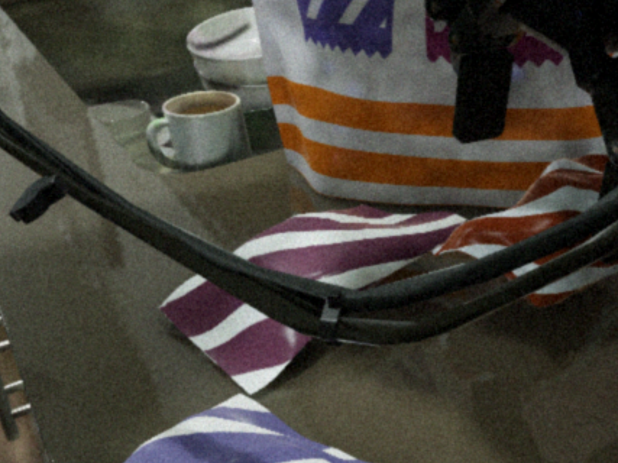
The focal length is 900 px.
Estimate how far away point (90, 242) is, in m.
0.445
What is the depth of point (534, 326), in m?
0.352
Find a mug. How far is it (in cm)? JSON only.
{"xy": [212, 120], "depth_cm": 98.7}
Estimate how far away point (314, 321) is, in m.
0.197
